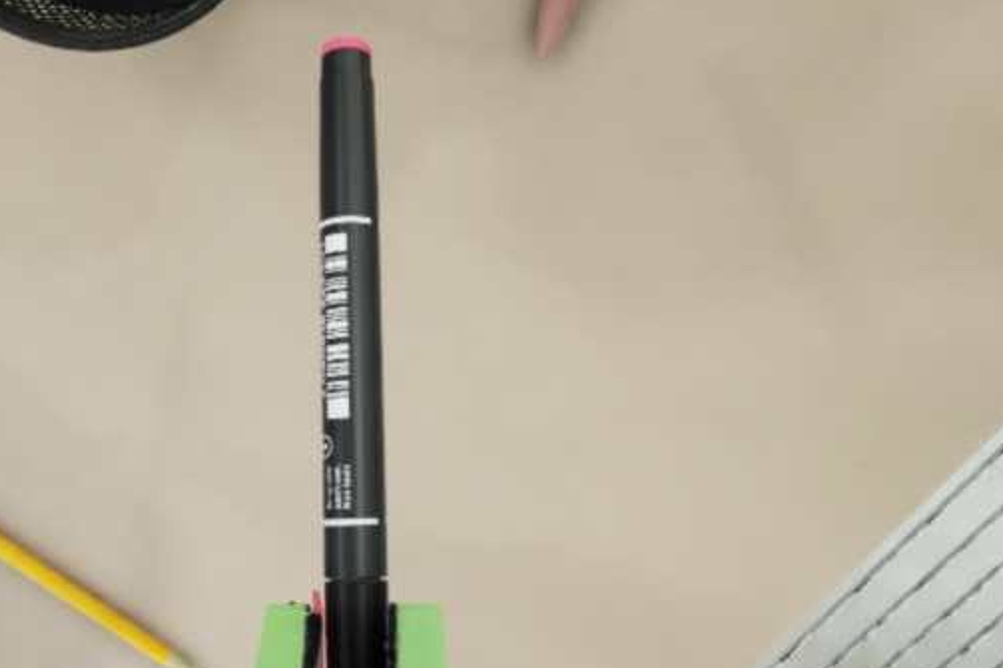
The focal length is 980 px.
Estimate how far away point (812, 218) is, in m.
0.314
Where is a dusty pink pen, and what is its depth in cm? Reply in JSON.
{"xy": [559, 6], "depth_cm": 27.3}
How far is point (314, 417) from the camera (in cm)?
36.1
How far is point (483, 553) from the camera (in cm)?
39.4
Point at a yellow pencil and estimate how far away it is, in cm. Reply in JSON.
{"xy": [54, 585], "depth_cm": 40.1}
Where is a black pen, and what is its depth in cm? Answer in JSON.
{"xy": [351, 148], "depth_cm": 16.9}
